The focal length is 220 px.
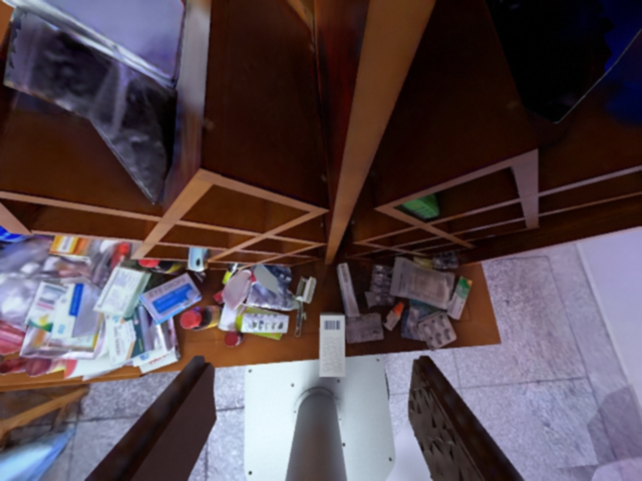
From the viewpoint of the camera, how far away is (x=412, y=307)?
480 millimetres

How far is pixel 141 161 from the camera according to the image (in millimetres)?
156

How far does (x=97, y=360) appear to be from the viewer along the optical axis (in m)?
0.437

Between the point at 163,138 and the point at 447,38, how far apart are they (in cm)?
23.0

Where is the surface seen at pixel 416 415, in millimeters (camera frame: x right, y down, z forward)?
(32, 59, 73)

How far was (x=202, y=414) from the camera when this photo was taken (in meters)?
0.070

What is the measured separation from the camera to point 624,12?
0.135 metres

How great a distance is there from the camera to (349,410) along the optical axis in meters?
0.858

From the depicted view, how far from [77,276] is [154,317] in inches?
7.82

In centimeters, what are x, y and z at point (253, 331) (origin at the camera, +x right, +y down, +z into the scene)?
(-14.0, 18.8, 44.6)

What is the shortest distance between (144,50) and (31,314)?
1.787 feet

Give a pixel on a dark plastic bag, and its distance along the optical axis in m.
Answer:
[108,83], 0.149 m

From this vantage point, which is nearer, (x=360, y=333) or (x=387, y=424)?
(x=360, y=333)

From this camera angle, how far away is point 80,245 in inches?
16.98

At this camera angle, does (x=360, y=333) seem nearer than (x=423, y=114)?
No

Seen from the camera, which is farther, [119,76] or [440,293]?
[440,293]

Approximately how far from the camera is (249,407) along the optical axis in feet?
2.815

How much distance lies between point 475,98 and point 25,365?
818 mm
